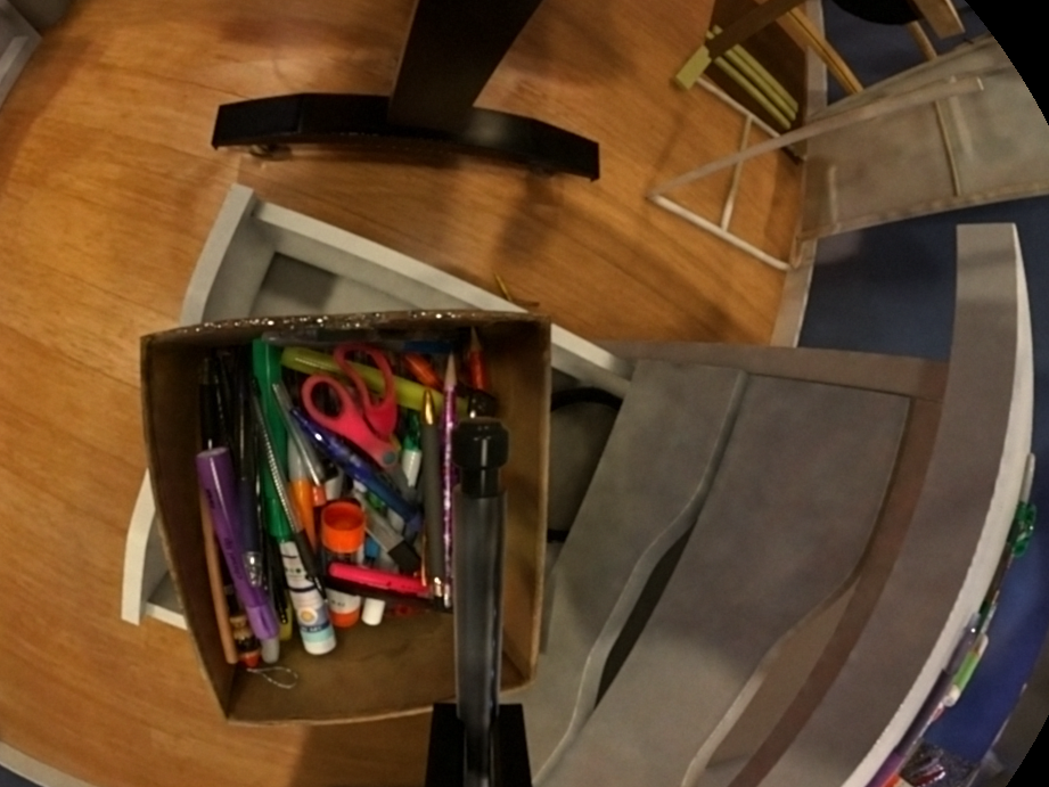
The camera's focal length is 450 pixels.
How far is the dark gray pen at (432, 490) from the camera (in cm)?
27.9
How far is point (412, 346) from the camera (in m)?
0.270
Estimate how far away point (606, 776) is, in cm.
19.6
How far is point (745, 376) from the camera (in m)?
0.222
